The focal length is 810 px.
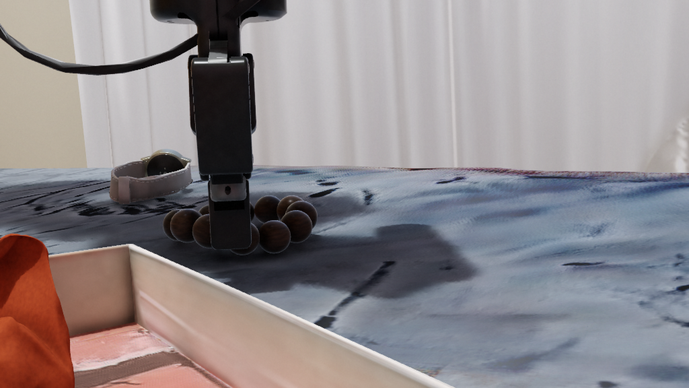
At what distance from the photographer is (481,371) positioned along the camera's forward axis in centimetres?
28.8

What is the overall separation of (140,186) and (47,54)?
171.6cm

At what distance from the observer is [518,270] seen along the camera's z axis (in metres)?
0.423

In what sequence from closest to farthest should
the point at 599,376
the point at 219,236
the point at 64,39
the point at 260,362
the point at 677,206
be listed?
the point at 260,362, the point at 599,376, the point at 219,236, the point at 677,206, the point at 64,39

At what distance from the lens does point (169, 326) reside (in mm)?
314

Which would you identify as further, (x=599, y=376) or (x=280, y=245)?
(x=280, y=245)

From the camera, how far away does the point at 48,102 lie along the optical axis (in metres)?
2.251

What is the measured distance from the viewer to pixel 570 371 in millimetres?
285

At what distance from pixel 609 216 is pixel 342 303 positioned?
8.98 inches

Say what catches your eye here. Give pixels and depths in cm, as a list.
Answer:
- brown wooden bead bracelet (293, 224): 48.5 cm
- wristwatch (159, 165): 72.2 cm

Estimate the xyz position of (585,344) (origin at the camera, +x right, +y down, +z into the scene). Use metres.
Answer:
(0.092, 0.057, 0.310)

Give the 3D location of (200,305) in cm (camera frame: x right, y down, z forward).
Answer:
(-5.1, 3.9, 28.7)

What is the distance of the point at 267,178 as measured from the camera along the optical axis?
2.555 feet

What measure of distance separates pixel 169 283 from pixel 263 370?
7.5 centimetres

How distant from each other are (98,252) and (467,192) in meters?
0.362

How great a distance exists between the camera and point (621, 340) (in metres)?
0.312

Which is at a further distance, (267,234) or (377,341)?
(267,234)

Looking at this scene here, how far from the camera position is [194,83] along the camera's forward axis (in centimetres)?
38.9
